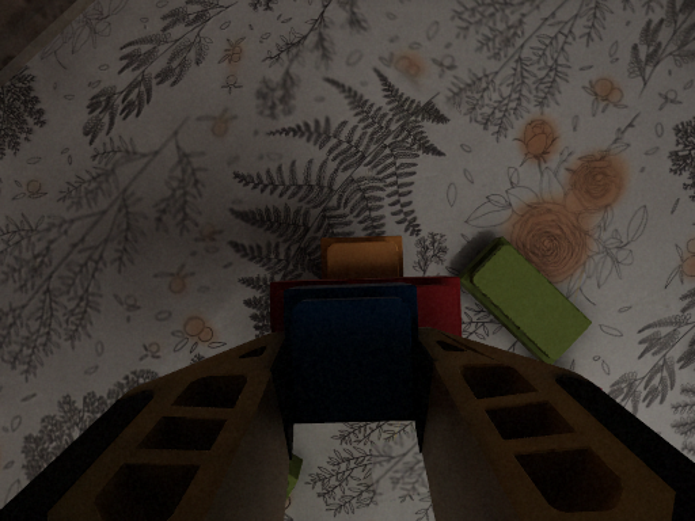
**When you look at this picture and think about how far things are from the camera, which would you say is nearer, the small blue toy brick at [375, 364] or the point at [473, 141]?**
The small blue toy brick at [375, 364].

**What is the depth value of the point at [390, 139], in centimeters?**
20.1cm.

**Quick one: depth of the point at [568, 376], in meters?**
0.067m.

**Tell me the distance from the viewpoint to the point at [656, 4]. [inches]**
7.9in.

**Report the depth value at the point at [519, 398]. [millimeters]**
62mm.

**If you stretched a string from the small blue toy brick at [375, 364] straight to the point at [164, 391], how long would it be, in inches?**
1.7in.

